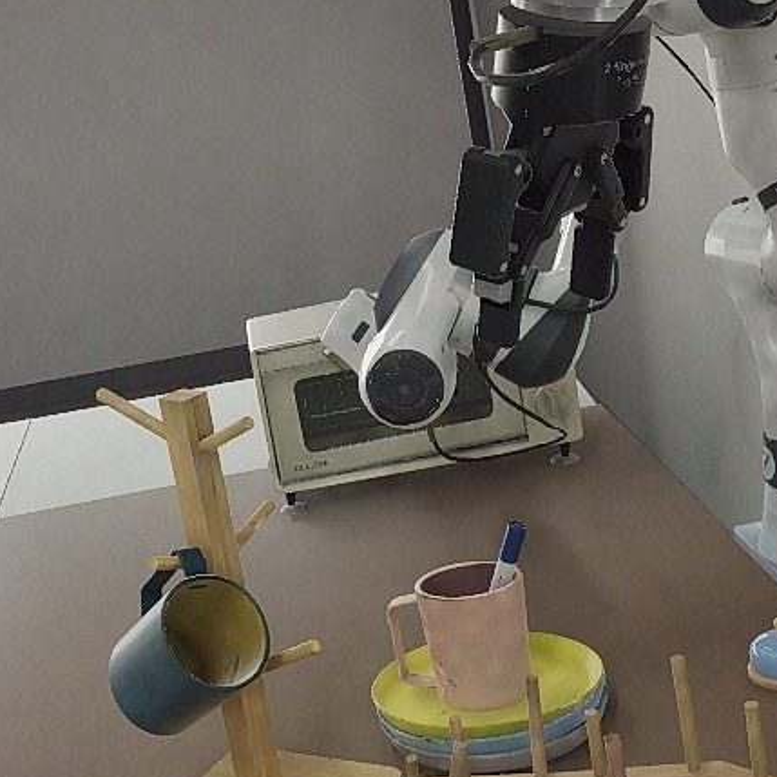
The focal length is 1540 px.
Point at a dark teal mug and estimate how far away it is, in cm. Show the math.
Location: (187, 665)
Edges: (124, 715), (240, 585)
Size in pixels = √((240 - 124)² + (715 - 585)²) = 174 px
Real size ≈ 12.2 cm
Distance = focal length · real size / size in pixels = 1540 · 12.2 / 174 = 108.0 cm
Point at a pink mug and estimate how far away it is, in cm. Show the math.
Location: (495, 661)
Edges: (451, 565), (465, 711)
Size in pixels = √((465 - 451)² + (711 - 565)²) = 147 px
Real size ≈ 12.0 cm
Distance = focal length · real size / size in pixels = 1540 · 12.0 / 147 = 125.7 cm
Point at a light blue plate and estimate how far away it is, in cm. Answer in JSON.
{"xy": [500, 745], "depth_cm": 114.7}
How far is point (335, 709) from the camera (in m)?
1.308
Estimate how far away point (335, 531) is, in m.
1.713
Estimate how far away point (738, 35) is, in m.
1.487
